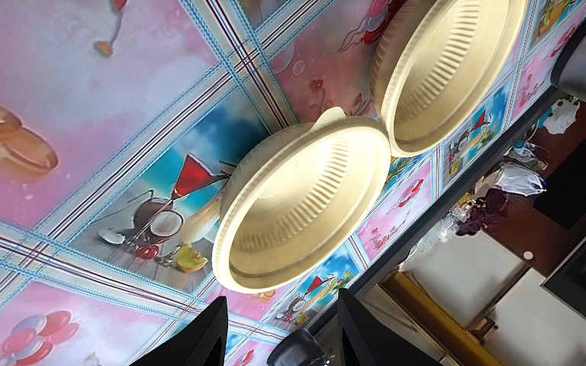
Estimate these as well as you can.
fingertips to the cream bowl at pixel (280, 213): 182 millimeters
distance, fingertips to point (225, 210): 106 millimeters
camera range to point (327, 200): 340 millimeters
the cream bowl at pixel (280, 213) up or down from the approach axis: down
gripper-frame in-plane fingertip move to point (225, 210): left by 38 millimeters / down by 11 millimeters
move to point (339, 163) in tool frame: right by 41 millimeters / down by 12 millimeters / forward by 180 millimeters
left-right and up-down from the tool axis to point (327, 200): right by 33 millimeters / down by 45 millimeters
